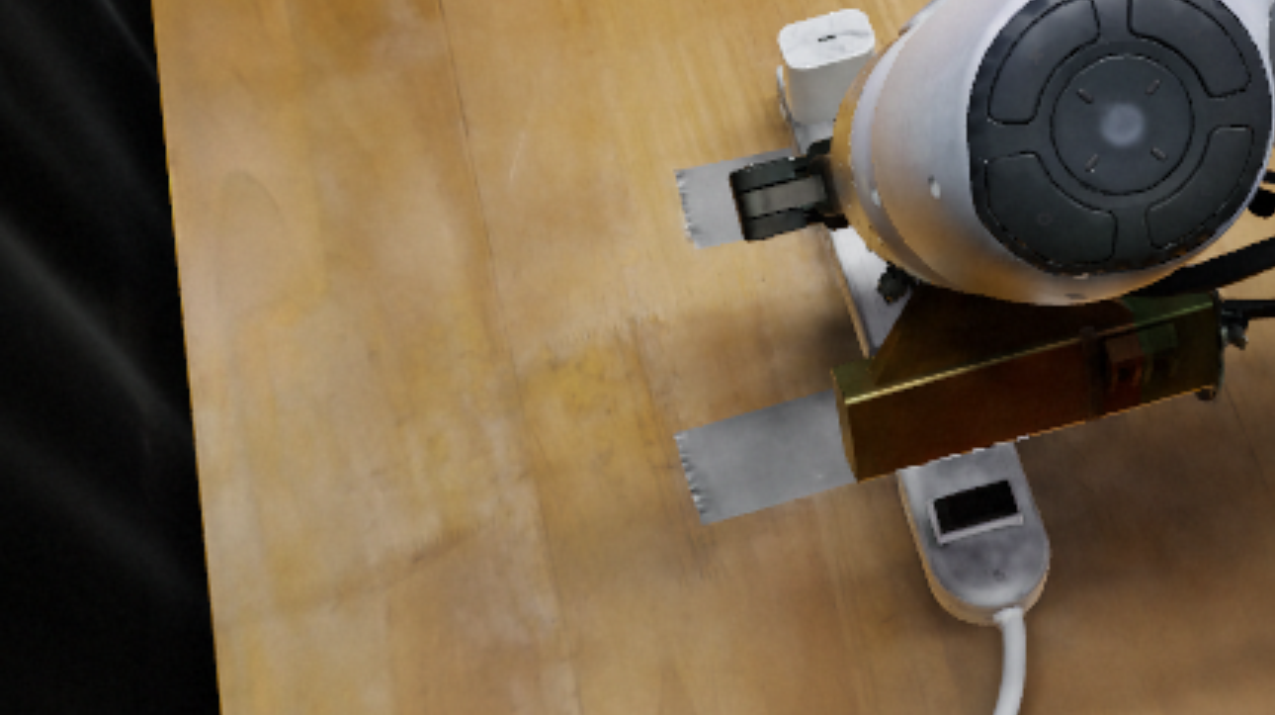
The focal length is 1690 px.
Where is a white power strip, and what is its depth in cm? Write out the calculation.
Position in the image: (971, 559)
Edges: (922, 560), (1040, 521)
Size in pixels = sqrt((1040 - 922)**2 + (560 - 521)**2) = 124 px
Real size ~ 5.1 cm
Depth = focal length * real size / size in pixels = 1690 * 5.1 / 124 = 69.5 cm
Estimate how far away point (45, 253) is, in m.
0.782
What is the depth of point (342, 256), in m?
0.815
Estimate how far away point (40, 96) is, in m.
0.806
